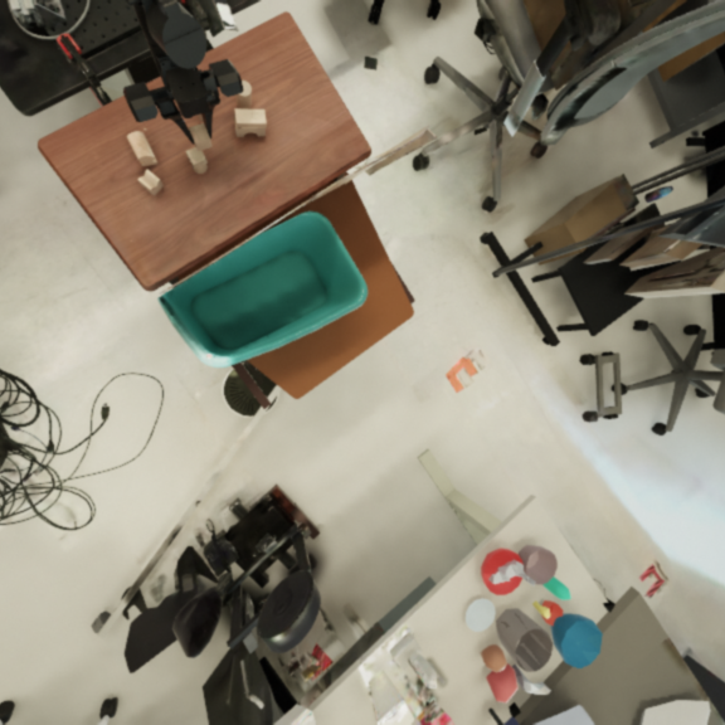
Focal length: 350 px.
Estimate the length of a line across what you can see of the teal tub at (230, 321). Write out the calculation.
Real span ≈ 40.2 cm
Edge pixels: (182, 338), (347, 250)
Span in the image = sqrt((347 - 182)^2 + (338 - 250)^2) = 187 px
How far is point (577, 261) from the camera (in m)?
1.59
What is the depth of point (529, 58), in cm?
111.0
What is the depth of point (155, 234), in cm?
72.7
